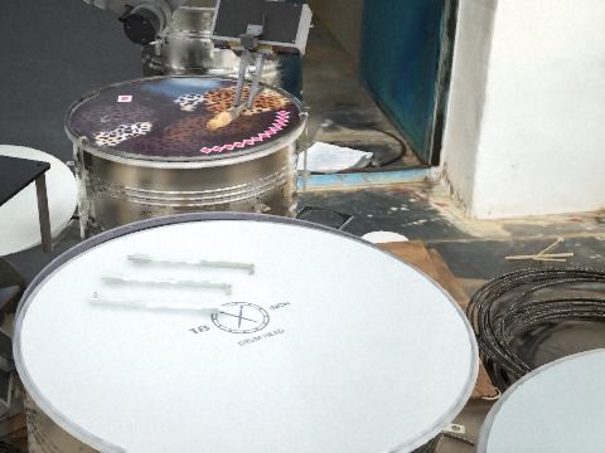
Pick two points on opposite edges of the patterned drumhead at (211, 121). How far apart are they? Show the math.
True size ≈ 41.3 cm
Edges: (64, 121), (306, 121)
Size in pixels = 306 - 64 = 242 px
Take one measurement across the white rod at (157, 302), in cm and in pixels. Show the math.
True size ≈ 14.8 cm
Edges: (89, 298), (226, 307)
Size in pixels = √((226 - 89)² + (307 - 298)²) = 137 px
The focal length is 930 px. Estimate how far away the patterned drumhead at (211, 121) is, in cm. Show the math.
Distance = focal length × true size / size in pixels = 930 × 41.3 / 242 = 158.7 cm
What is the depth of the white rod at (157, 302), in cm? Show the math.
Distance = focal length × true size / size in pixels = 930 × 14.8 / 137 = 100.5 cm
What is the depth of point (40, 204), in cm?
176.5
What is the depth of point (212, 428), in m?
0.823
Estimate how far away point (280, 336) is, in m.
0.954
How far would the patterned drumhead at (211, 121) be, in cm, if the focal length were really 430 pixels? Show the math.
Distance = focal length × true size / size in pixels = 430 × 41.3 / 242 = 73.4 cm
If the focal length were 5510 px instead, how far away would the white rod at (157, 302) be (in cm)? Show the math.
Distance = focal length × true size / size in pixels = 5510 × 14.8 / 137 = 595.2 cm
